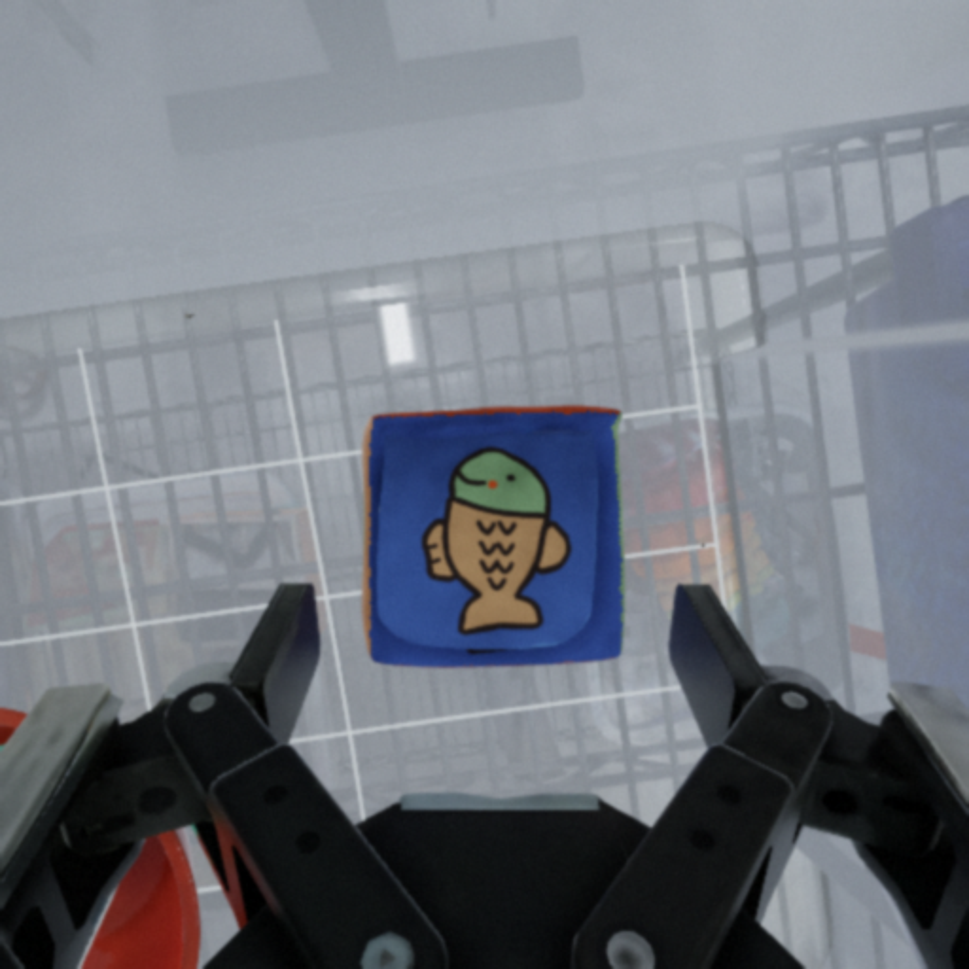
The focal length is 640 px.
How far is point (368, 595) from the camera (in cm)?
19.4
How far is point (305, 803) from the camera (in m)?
0.085
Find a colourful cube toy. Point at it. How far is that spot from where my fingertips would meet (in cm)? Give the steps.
Where the fingertips would meet: pixel (494, 587), depth ≈ 16.6 cm
Colourful cube toy: pixel (447, 587), depth ≈ 18.2 cm
Ahead = object depth − fingertip depth = 18.2 − 16.6 = 1.6 cm
Right of the fingertips ≈ -1.3 cm
Down from the fingertips ≈ 0.3 cm
Total distance = √(ahead² + right² + down²) = √(1.6² + (-1.3)² + 0.3²) = 2.1 cm
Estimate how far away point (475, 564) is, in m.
0.180
